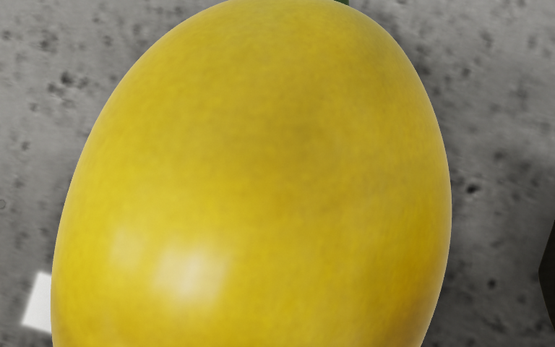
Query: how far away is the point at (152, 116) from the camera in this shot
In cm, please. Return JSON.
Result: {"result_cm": 7.9}
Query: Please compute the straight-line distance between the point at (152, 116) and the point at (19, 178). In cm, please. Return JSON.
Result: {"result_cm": 7.3}
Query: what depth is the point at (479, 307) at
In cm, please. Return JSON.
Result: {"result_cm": 13.3}
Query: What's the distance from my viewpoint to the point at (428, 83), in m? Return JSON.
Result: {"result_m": 0.137}
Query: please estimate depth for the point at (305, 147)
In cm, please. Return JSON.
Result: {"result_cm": 7.6}
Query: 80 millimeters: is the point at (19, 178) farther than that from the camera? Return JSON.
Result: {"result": true}
